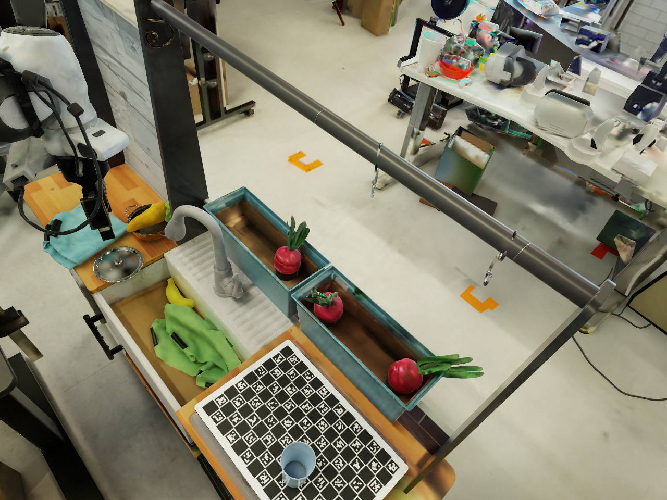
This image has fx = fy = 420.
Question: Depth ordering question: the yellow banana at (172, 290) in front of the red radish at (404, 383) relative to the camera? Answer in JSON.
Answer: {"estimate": false}

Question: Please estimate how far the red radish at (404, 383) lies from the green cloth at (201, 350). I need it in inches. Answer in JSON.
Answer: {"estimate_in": 17.8}

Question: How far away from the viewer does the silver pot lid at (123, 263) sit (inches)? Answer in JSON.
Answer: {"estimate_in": 35.7}

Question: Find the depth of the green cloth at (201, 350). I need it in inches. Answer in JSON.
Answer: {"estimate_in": 34.7}

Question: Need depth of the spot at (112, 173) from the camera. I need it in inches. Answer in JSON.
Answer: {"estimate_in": 43.0}

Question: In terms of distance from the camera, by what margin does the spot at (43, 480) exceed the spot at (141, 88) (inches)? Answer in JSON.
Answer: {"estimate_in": 12.1}

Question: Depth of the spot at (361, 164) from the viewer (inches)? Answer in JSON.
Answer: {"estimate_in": 85.6}

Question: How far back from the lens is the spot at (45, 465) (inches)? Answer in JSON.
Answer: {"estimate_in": 45.1}

